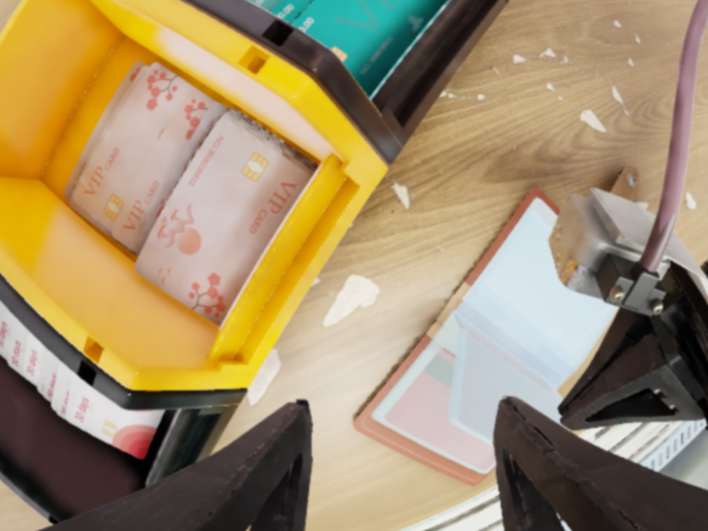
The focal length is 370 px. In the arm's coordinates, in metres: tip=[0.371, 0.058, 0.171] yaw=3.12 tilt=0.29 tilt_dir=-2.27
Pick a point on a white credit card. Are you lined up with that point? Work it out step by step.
White credit card: pixel (216, 113)
Where the gripper would land: (361, 316)
Error right in the image ≈ -0.070 m
Error up in the image ≈ 0.105 m
Image right, in the arm's axes = (cos(yaw), sin(yaw)) = (cos(3.12), sin(3.12)) = (-1.000, 0.022)
Image up, in the arm's axes = (-sin(yaw), cos(yaw)) = (-0.022, -1.000)
Move = error right * image right + error up * image up = -0.070 * (-1.000, 0.022) + 0.105 * (-0.022, -1.000) = (0.068, -0.107) m
Goal = tip + move = (0.371, 0.058) + (0.068, -0.107) = (0.439, -0.049) m
Distance to move = sqrt(0.068^2 + (-0.107)^2) = 0.127 m
Lined up (within 0.02 m)? 0.127 >= 0.02, so no
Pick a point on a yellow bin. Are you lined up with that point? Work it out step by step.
Yellow bin: pixel (28, 125)
Where the gripper would land: (361, 316)
Error right in the image ≈ -0.175 m
Error up in the image ≈ 0.108 m
Image right, in the arm's axes = (cos(yaw), sin(yaw)) = (cos(3.12), sin(3.12)) = (-1.000, 0.022)
Image up, in the arm's axes = (-sin(yaw), cos(yaw)) = (-0.022, -1.000)
Move = error right * image right + error up * image up = -0.175 * (-1.000, 0.022) + 0.108 * (-0.022, -1.000) = (0.173, -0.112) m
Goal = tip + move = (0.371, 0.058) + (0.173, -0.112) = (0.544, -0.054) m
Distance to move = sqrt(0.173^2 + (-0.112)^2) = 0.206 m
Lined up (within 0.02 m)? 0.206 >= 0.02, so no
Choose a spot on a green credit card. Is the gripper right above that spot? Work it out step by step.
Green credit card: pixel (284, 11)
Where the gripper would land: (361, 316)
Error right in the image ≈ -0.038 m
Error up in the image ≈ 0.157 m
Image right, in the arm's axes = (cos(yaw), sin(yaw)) = (cos(3.12), sin(3.12)) = (-1.000, 0.022)
Image up, in the arm's axes = (-sin(yaw), cos(yaw)) = (-0.022, -1.000)
Move = error right * image right + error up * image up = -0.038 * (-1.000, 0.022) + 0.157 * (-0.022, -1.000) = (0.035, -0.158) m
Goal = tip + move = (0.371, 0.058) + (0.035, -0.158) = (0.406, -0.100) m
Distance to move = sqrt(0.035^2 + (-0.158)^2) = 0.162 m
Lined up (within 0.02 m)? 0.162 >= 0.02, so no
